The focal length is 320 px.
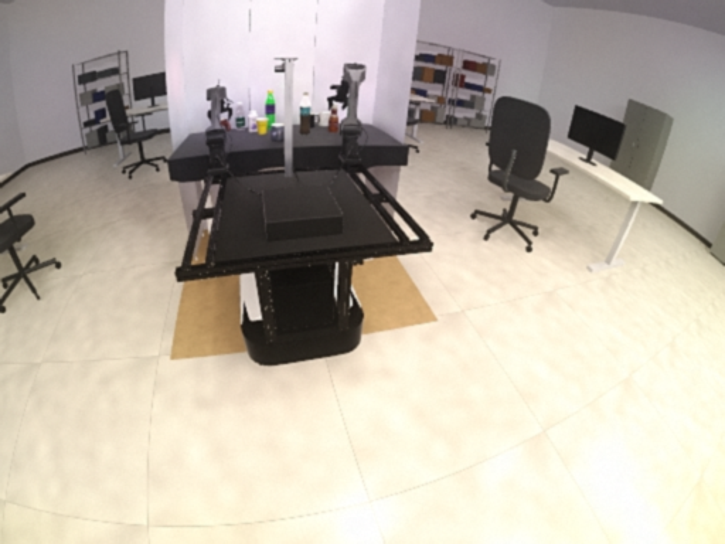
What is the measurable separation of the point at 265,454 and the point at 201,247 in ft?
4.980

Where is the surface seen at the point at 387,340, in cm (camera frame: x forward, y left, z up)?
(152.5, -11.9, -33.0)

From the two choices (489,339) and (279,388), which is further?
(489,339)

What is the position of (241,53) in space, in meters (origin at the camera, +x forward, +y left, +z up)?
(1.538, 0.729, 1.317)

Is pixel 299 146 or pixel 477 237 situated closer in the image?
pixel 299 146

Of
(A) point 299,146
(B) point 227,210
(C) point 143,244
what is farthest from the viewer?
(C) point 143,244

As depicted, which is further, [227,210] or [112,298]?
[112,298]

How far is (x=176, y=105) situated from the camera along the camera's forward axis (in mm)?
1421

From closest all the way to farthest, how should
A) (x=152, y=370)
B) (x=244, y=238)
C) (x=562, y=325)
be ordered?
(x=244, y=238)
(x=152, y=370)
(x=562, y=325)

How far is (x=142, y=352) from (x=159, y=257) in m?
0.850

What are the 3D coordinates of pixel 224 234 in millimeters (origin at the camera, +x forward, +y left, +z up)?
(892, 409, 111)

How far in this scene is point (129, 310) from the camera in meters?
1.486

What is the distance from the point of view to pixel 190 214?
5.910 ft

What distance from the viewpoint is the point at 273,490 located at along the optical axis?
2.970 ft

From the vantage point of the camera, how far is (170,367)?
1.253 meters

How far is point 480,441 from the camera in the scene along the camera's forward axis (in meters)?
1.109

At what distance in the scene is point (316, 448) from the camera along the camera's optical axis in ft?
3.480

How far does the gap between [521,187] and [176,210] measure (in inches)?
111.06

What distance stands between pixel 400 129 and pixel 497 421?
1544 millimetres

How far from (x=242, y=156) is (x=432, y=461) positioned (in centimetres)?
155.1

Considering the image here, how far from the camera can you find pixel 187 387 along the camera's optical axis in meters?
1.189

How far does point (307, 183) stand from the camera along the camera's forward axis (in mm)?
1239

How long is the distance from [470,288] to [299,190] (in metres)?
1.296
